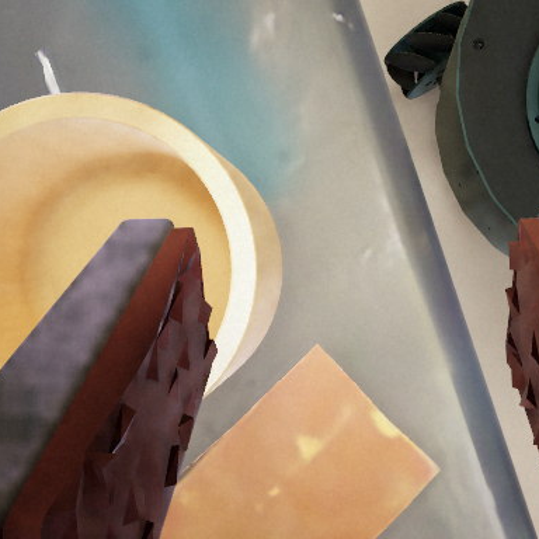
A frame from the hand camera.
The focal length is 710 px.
1. lateral delta fingertips to the small white strip at pixel x=48, y=73
A. 0.10 m to the left B. 0.10 m to the right
A
2. Where is point x=302, y=437 vertically relative to where my hand is pointing, in the wrist camera image?
A. 0.12 m down B. 0.12 m up
A
3. the move, not forward, that aims the claw at point x=271, y=452?
A. 0.03 m to the right and 0.12 m down B. 0.03 m to the right and 0.12 m up C. 0.03 m to the left and 0.12 m up D. 0.03 m to the left and 0.12 m down
D
4. Is point x=287, y=402 less than 0.09 m from where the fingers end?
A. No B. Yes
A
5. which way to nudge the arm for point x=302, y=437, left or right
A. left B. right
A
6. Determine the axial distance between the fingertips and the small white strip at pixel x=48, y=73.
A. 0.17 m B. 0.09 m
A
7. How far does the hand have to reach forward to get level with point x=271, y=452?
A. 0.25 m B. 0.06 m C. 0.12 m
C
